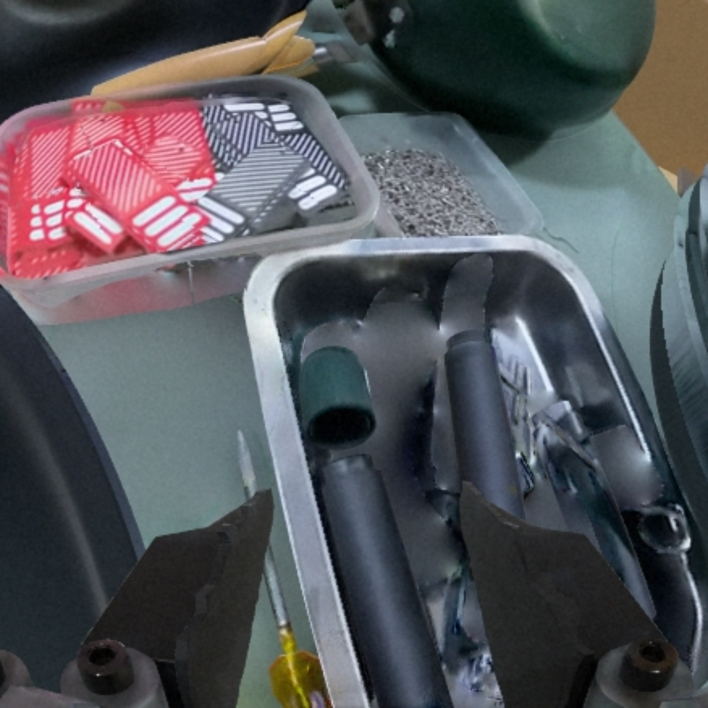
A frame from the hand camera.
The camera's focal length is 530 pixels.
- Find the depth of the clear box @ column 461, row 139. Give it in centimetres. Answer in JSON.
- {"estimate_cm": 34.4}
- How far away from the viewer does point column 246, row 167 sit in centimetres? Answer in JSON.
- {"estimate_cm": 24.8}
- Compared with point column 199, row 60, is point column 678, row 450 farther from the camera? Answer in JSON.
- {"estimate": false}
- What's the depth to point column 130, row 210 in centimetres? Answer in JSON.
- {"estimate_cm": 21.8}
- Measure how far point column 317, row 682 and the clear box @ column 461, row 139 are from each other. Give it in centimetres. Answer in JSON.
- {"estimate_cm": 33.4}
- Could you work out the distance between point column 678, row 450 and point column 330, row 545 in centimetres? Answer in JSON.
- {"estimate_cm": 17.5}
